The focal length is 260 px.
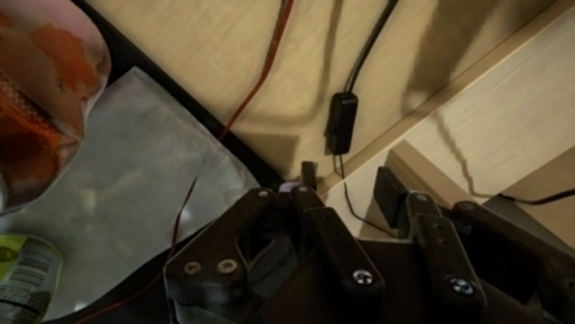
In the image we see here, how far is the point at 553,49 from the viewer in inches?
9.41

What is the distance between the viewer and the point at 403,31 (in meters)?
0.205

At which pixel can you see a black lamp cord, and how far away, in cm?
(385, 19), 18.6 cm

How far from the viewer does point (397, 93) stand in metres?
0.241

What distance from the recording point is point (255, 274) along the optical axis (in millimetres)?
315

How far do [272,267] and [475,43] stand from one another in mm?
313

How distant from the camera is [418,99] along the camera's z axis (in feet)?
0.827

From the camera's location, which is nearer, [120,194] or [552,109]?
[120,194]

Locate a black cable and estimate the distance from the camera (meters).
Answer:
(550, 199), 0.264 meters

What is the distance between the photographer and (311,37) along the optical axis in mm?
188

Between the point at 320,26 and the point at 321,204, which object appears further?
the point at 320,26

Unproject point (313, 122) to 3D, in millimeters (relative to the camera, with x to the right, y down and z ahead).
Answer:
(24, -36, 235)

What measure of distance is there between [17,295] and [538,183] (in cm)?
58.5

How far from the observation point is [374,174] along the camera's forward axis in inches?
10.90

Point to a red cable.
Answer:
[290, 3]

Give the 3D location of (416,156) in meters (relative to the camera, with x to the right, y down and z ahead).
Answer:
(0.120, -0.005, 0.238)

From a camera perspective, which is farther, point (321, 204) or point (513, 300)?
point (321, 204)

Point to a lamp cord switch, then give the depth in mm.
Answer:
[340, 132], 224 mm

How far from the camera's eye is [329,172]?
28.1 cm

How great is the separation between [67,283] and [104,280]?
3.4cm
